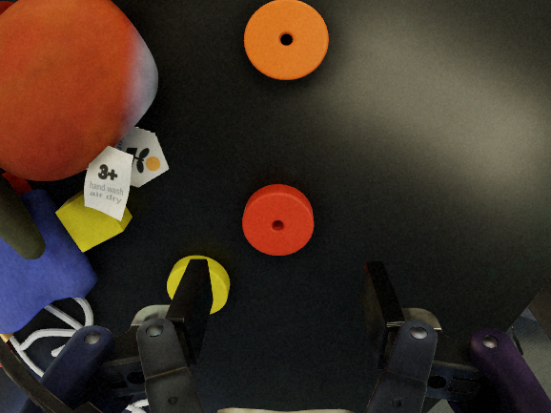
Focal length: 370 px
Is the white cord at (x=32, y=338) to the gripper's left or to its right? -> left
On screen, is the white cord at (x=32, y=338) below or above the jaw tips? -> below
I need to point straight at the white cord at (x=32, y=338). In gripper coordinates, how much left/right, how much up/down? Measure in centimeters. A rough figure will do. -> left: 19, down: 9
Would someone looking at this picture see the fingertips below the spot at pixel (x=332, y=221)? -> yes
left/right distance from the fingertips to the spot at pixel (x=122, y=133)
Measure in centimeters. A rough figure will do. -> left: 6
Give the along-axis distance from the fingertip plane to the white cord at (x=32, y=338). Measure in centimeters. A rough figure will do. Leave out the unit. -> 3
